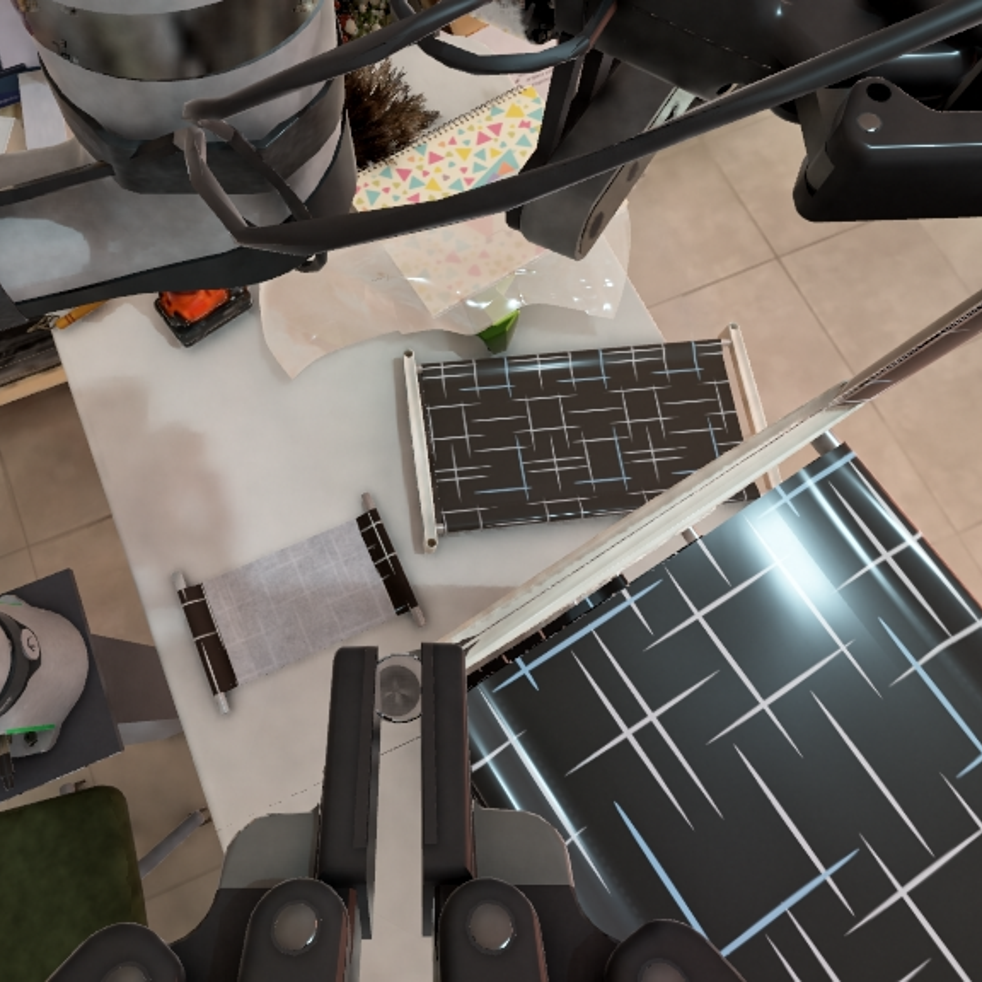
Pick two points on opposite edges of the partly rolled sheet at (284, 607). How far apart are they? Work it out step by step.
True span ≈ 25.9 cm
Edge pixels: (196, 644), (398, 560)
Span in the image = √((398 - 196)² + (644 - 560)²) = 219 px
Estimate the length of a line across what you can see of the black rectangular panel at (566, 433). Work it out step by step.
True span ≈ 46.0 cm
Edge pixels: (412, 452), (763, 411)
Span in the image = √((763 - 412)² + (452 - 411)²) = 353 px
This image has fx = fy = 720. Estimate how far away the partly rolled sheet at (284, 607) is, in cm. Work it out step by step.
Distance = focal length · true span / span in the image = 720 · 25.9 / 219 = 85.2 cm
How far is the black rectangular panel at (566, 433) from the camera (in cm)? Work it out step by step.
Distance = focal length · true span / span in the image = 720 · 46.0 / 353 = 93.8 cm
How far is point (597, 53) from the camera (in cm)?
25.6
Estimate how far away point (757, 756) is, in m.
0.30
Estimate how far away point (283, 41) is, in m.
0.21
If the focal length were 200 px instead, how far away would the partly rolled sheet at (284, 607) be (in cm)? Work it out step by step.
Distance = focal length · true span / span in the image = 200 · 25.9 / 219 = 23.7 cm
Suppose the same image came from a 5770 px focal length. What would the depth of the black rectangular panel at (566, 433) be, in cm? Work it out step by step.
Distance = focal length · true span / span in the image = 5770 · 46.0 / 353 = 751.9 cm
